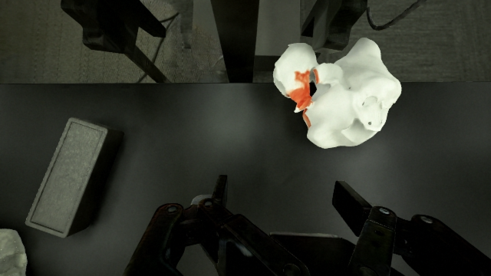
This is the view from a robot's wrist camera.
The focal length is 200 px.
Input: From the image, estimate how long the grey block really is.
A: 272mm
B: 126mm
Output: B: 126mm
